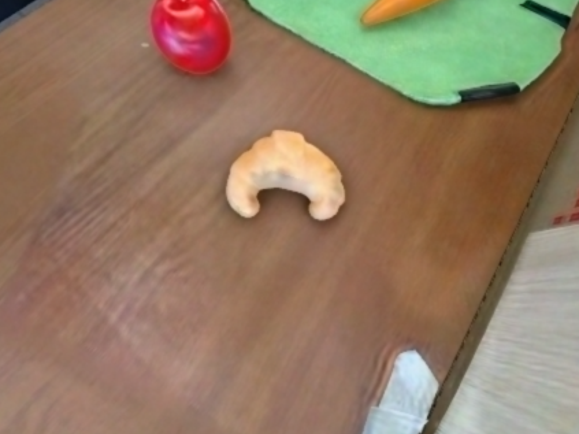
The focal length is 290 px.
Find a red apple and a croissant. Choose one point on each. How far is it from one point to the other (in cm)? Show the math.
Red apple: at (195, 15), depth: about 15.5 cm
Croissant: at (245, 178), depth: about 15.5 cm
Difference in the image plane: about 9.0 cm
Depth difference = 15.5 - 15.5 = 0.0 cm
Distance = sqrt(difference in the image plane^2 + depth difference^2) = sqrt(9.0^2 + 0.0^2) = 9.0 cm
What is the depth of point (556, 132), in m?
0.202
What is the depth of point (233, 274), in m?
0.155
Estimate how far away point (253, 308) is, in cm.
15.0
